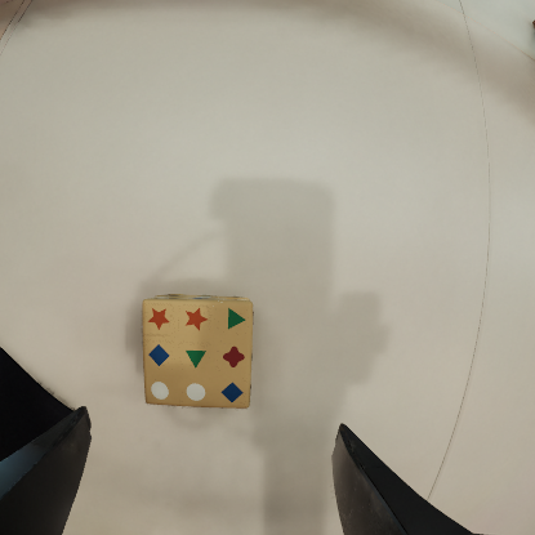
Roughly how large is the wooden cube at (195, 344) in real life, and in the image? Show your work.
Actual size ≈ 5.9 cm
Opposite edges: (193, 407), (198, 295)
Size in the image = sqrt((198 - 193)^2 + (407 - 295)^2) = 112 px
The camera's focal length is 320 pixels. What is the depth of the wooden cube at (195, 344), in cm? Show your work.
Depth = focal length * actual size / size in the image = 320 * 5.9 / 112 = 16.9 cm
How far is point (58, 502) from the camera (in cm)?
7.3
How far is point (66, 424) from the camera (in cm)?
8.6
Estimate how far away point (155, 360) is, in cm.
15.9
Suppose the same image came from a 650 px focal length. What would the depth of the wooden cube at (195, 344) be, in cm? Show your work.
Depth = focal length * actual size / size in the image = 650 * 5.9 / 112 = 34.2 cm
